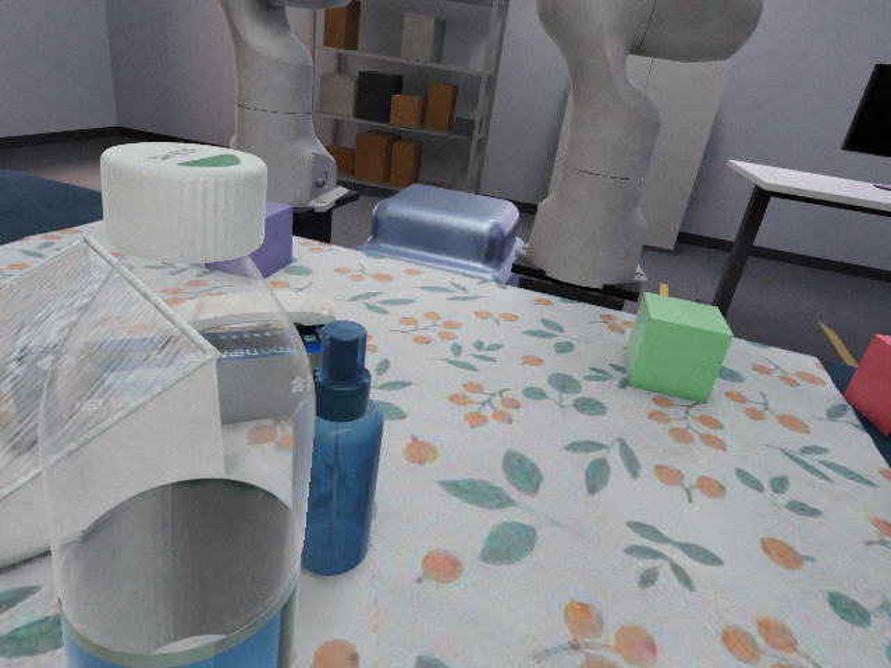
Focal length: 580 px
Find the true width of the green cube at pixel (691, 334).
approximately 0.091 meters
